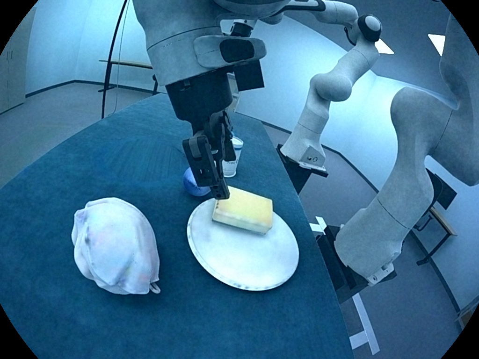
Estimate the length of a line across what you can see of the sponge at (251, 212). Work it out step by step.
Physical size ~ 10.7 cm
Endpoints: (215, 202), (272, 218)
Size in the image = sqrt((272 - 215)**2 + (218 - 202)**2) = 59 px
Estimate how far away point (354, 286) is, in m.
0.274
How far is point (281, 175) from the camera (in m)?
0.590
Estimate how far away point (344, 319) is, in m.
0.876
